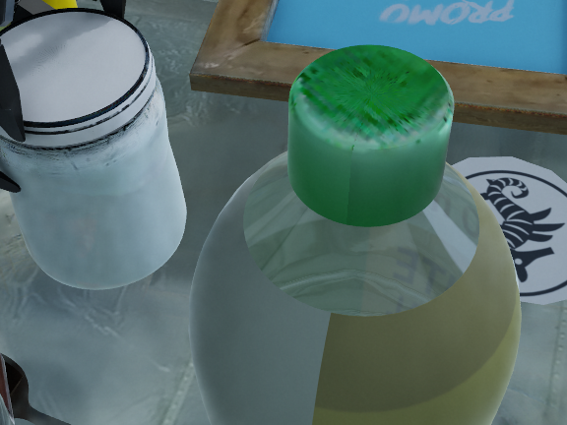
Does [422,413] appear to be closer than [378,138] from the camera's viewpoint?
No

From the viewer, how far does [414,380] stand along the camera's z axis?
0.192 metres

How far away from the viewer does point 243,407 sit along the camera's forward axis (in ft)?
0.681

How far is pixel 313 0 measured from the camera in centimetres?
66.5

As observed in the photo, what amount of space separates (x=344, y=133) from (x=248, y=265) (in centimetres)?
4.5

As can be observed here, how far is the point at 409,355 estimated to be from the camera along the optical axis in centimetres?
18.9

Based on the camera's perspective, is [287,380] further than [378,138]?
Yes

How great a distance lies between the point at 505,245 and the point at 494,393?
3.5 centimetres

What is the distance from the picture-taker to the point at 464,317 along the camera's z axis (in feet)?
0.633

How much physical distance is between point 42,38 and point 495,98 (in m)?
0.284

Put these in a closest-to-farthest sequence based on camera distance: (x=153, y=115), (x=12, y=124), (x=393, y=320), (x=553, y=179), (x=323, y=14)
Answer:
(x=393, y=320), (x=12, y=124), (x=153, y=115), (x=553, y=179), (x=323, y=14)

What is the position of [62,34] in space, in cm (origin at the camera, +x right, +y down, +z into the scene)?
(-11.0, -8.8, 44.5)

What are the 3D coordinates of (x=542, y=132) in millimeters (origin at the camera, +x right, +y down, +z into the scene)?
(167, -52, 570)

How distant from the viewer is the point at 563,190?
0.537m

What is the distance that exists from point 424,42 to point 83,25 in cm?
27.2

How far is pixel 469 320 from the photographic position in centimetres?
19.4

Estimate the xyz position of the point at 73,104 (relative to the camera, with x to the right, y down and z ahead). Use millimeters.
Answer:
(-97, -50, 412)

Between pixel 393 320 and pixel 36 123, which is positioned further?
pixel 36 123

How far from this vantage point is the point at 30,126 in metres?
0.404

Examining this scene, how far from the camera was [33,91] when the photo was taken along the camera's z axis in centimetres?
41.8

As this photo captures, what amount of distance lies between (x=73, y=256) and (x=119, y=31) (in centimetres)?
12.0

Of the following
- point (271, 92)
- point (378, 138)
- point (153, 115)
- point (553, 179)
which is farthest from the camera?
point (271, 92)

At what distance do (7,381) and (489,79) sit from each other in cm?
34.8
